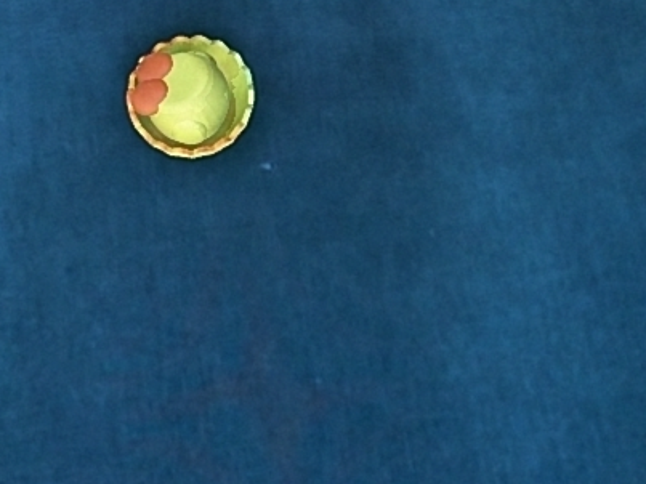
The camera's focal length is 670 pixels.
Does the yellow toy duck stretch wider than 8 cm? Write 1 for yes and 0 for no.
0
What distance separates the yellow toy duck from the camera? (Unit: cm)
22.9
